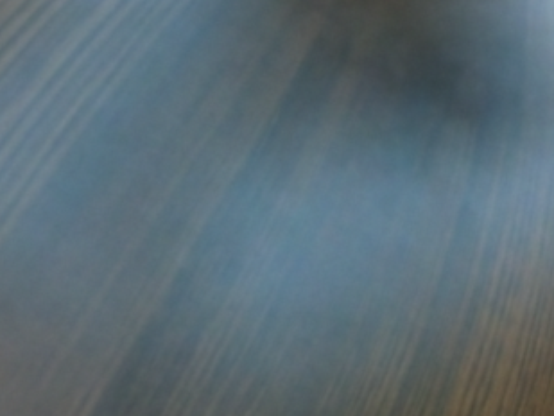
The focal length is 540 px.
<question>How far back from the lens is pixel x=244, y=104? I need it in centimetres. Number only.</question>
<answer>16.4</answer>
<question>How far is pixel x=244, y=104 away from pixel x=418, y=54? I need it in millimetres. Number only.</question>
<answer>70</answer>
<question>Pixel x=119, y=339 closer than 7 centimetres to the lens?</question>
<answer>No.</answer>
